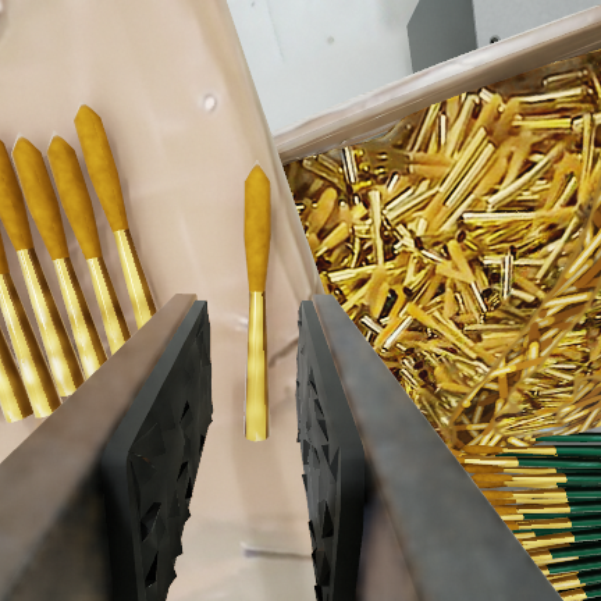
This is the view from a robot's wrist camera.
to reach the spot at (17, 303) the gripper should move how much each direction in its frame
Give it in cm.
It needs 5.9 centimeters to the left, 0.3 centimeters up and 2.7 centimeters forward.

